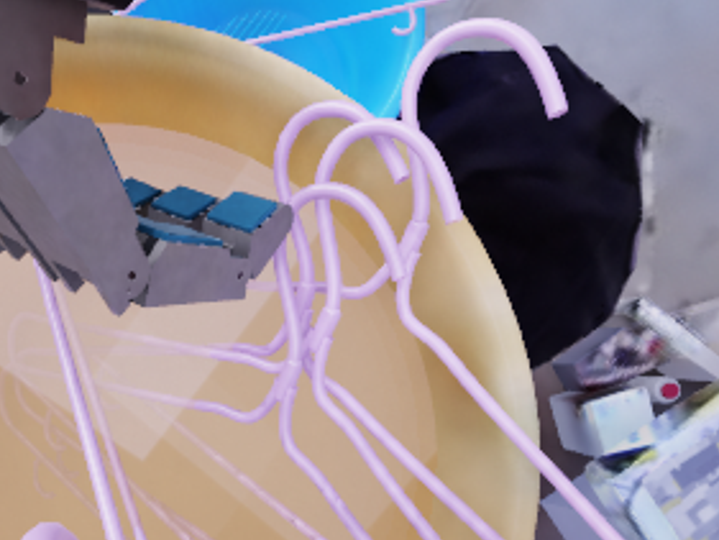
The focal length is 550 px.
1. Which one's nearer, the spot at 510,231 or the spot at 195,218?
the spot at 195,218
2. Guess how far the spot at 617,495 is from the lens. Round it.
~0.91 metres
3. What's the distance from my viewpoint to the spot at 564,300? Round it.
~0.83 metres
4. how much deeper in the frame is the spot at 600,474 than the spot at 341,420
Round it.
~0.70 metres
5. Quick one: depth of the spot at 298,139? Round it.
~0.26 metres
6. Between the spot at 341,420 and the spot at 195,218, how far is it? Round it.
~0.10 metres
7. Checking: how far is the spot at 298,139 from the spot at 600,474? Round it.
~0.85 metres
